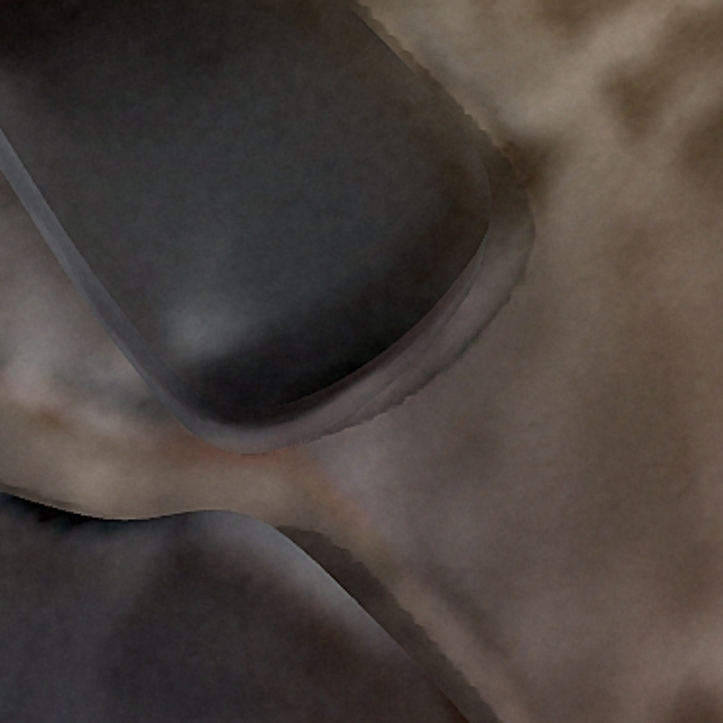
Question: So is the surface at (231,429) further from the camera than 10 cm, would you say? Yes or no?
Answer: Yes.

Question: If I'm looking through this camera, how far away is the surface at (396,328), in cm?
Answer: 16.8 cm.

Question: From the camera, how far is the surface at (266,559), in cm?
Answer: 15.5 cm.

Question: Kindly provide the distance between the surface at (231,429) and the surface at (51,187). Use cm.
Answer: 3.7 cm.

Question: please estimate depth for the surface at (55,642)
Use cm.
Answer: 15.0 cm.

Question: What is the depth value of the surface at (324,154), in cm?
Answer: 18.0 cm.

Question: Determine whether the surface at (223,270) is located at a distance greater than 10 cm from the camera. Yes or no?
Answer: Yes.

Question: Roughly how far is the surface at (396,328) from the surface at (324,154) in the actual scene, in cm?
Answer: 2.7 cm.

